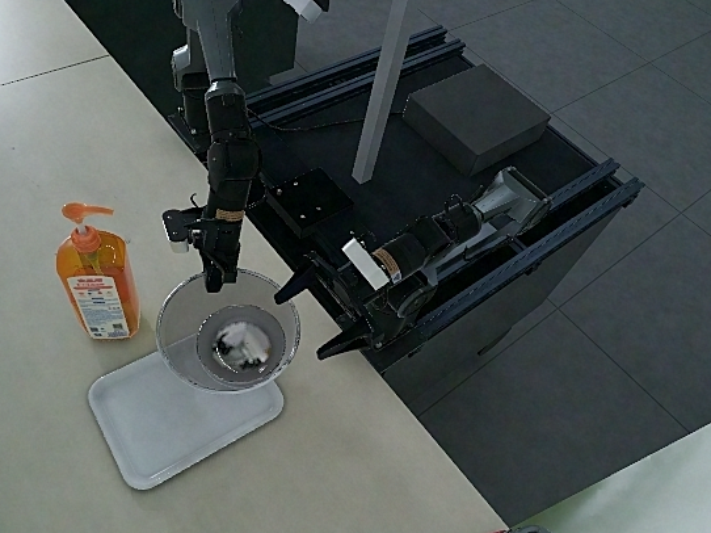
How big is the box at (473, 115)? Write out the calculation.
Physical span: about 24.5 cm
Opposite edges: (438, 82), (514, 152)
Span in the image = sqrt((514 - 438)^2 + (152 - 82)^2) = 103 px
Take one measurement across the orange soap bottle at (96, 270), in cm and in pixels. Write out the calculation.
Physical span: about 9.5 cm
Opposite edges: (61, 280), (129, 262)
Span in the image = sqrt((129 - 61)^2 + (280 - 262)^2) = 70 px
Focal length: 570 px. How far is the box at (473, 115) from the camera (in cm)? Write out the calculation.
Distance = focal length * physical span / span in the image = 570 * 24.5 / 103 = 135.6 cm
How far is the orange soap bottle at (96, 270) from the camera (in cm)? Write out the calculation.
Distance = focal length * physical span / span in the image = 570 * 9.5 / 70 = 77.4 cm
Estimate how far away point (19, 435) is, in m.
0.835
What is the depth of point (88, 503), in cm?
79.6
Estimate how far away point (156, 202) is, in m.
1.120
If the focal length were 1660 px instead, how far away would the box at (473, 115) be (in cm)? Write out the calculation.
Distance = focal length * physical span / span in the image = 1660 * 24.5 / 103 = 394.9 cm
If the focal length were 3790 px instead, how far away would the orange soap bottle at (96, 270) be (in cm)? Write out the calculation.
Distance = focal length * physical span / span in the image = 3790 * 9.5 / 70 = 514.4 cm
